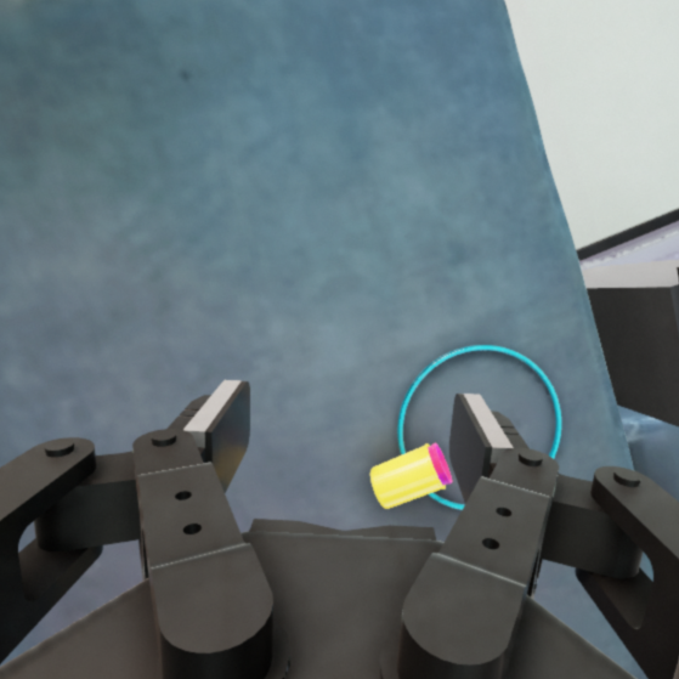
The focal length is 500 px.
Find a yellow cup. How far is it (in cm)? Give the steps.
Position in the image: (417, 476)
Opposite edges: (374, 491), (433, 467)
Span in pixels = sqrt((433 - 374)**2 + (491 - 467)**2) = 64 px
Physical span ~ 5.1 cm
Distance from the camera = focal length * physical span / span in pixels = 500 * 5.1 / 64 = 39.8 cm
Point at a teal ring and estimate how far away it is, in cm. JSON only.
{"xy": [484, 348], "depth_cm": 41.9}
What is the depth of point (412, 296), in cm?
41.3
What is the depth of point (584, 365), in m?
0.44
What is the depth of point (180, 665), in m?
0.05
